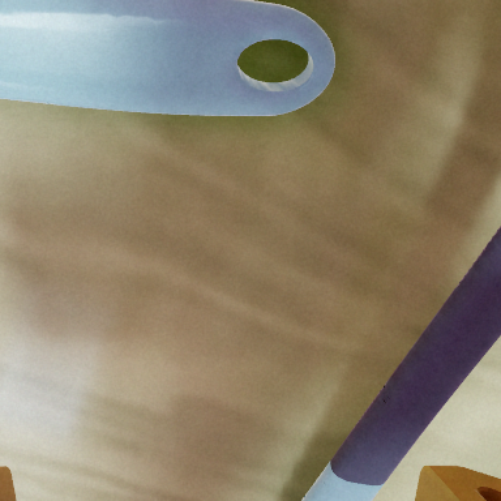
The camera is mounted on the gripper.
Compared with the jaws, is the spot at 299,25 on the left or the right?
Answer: Right, as far as I can tell.
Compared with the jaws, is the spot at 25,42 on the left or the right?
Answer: Left, as far as I can tell.
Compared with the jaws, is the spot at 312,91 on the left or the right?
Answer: Right, as far as I can tell.
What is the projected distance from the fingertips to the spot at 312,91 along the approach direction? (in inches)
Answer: 2.3 in forward.
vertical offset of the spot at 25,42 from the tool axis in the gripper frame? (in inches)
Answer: It's 2.3 in up in the gripper's frame.
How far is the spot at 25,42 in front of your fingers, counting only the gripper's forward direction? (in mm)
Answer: About 52 mm.
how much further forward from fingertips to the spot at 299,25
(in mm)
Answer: I'd say 57 mm.
